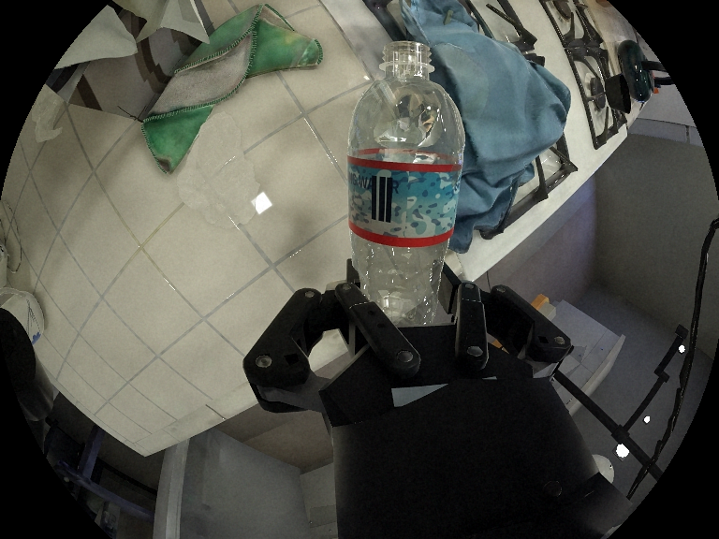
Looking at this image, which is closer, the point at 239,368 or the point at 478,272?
the point at 239,368

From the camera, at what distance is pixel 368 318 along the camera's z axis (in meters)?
0.10

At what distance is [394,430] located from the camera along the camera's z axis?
0.05 m

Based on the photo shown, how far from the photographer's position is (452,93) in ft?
0.55

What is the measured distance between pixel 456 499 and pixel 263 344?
0.263 feet

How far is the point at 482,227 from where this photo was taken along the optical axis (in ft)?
0.96

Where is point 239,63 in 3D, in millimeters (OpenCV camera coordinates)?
(-106, -182, 152)

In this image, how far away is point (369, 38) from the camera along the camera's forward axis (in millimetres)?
195

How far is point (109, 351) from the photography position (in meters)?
0.22

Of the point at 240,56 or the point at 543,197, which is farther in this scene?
the point at 543,197

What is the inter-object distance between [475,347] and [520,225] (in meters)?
0.34

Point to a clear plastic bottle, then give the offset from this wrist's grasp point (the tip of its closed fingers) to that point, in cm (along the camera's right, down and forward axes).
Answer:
(403,203), offset (-0.5, -3.1, -6.9)

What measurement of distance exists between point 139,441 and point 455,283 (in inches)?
25.68

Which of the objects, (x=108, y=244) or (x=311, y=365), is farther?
(x=311, y=365)

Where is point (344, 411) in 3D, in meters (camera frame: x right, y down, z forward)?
(-0.004, 0.042, 0.066)

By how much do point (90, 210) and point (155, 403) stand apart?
31.0cm

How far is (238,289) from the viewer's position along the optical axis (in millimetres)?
254

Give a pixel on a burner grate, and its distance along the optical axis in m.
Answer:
(562,150), 0.306 m

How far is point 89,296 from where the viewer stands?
191 mm
